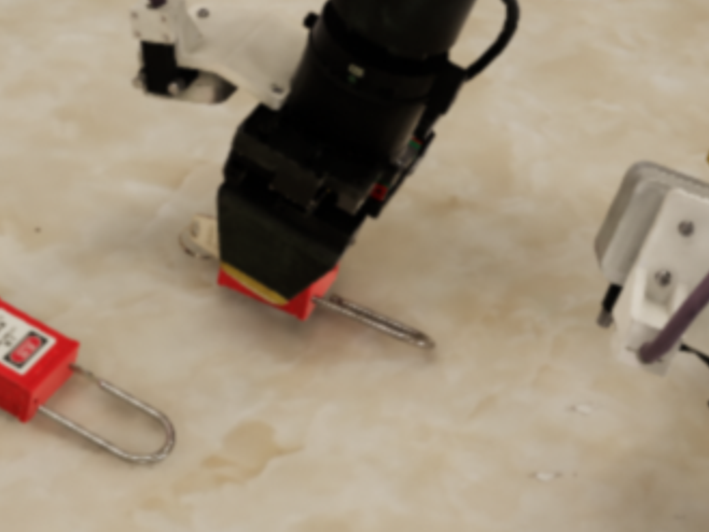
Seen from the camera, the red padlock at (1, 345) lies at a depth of 787 mm.
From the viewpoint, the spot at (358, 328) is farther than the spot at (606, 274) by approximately 194 mm.
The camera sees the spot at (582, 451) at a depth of 831 mm.
